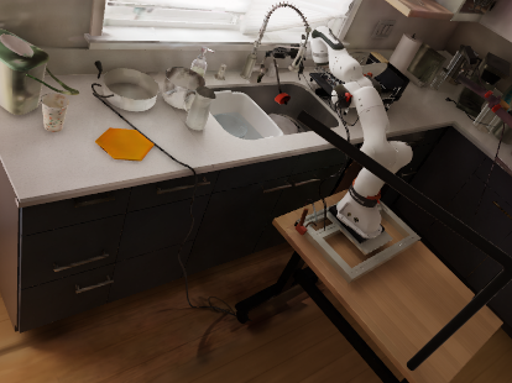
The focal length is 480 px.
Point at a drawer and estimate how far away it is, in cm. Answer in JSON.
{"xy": [38, 257], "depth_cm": 170.1}
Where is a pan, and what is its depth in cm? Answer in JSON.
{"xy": [128, 90], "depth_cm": 202.1}
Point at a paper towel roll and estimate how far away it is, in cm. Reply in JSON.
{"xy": [406, 53], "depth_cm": 298.1}
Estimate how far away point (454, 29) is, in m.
3.530
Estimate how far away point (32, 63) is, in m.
1.585
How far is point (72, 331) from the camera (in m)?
2.146
